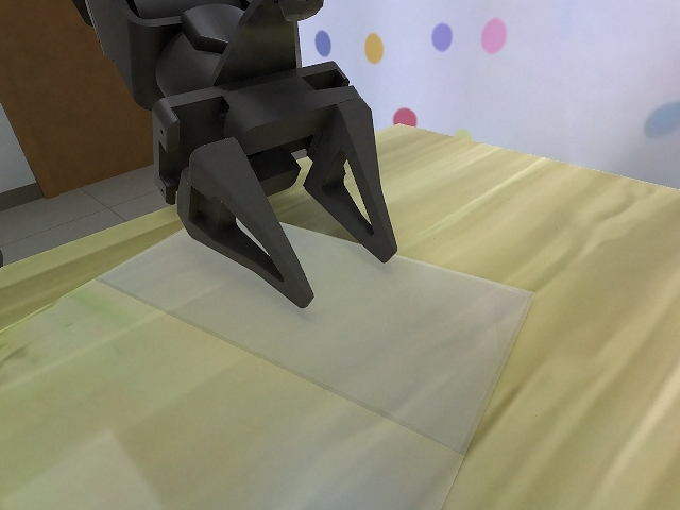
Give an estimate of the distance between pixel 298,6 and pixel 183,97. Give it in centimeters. 6.5
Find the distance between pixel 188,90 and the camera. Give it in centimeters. 22.1
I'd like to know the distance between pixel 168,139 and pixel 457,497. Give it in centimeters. 17.6
